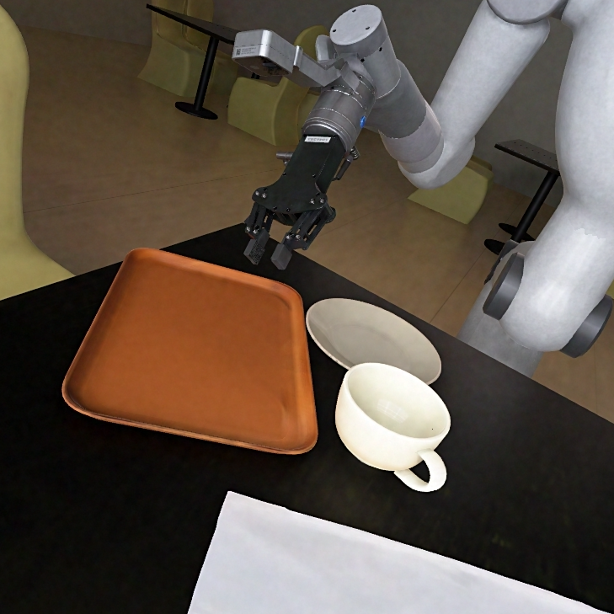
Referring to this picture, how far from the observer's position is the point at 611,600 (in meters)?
0.457

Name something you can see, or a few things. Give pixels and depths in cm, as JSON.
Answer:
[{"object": "white cup", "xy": [406, 417], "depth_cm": 53.3}, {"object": "orange tray", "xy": [251, 333], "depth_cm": 61.5}]

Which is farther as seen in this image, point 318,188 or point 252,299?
point 252,299

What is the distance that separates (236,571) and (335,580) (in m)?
0.073

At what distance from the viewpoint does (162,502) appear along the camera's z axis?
0.394 metres

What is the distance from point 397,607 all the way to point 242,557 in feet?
0.381

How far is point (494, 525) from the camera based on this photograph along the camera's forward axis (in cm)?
48.8

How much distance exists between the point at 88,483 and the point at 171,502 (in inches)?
2.35

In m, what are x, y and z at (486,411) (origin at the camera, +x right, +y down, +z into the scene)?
(0.215, 0.125, 0.646)

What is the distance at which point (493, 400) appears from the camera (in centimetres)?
67.4

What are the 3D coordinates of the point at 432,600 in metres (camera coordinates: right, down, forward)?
(0.092, 0.215, 0.396)

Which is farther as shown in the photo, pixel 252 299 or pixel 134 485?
pixel 252 299

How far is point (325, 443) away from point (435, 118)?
51.7 cm

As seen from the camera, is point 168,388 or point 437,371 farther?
point 437,371

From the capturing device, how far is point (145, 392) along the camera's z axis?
479 millimetres

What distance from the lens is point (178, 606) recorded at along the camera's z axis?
1.101 ft

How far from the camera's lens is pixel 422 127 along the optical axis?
75.3 cm

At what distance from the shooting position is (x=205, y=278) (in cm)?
68.6
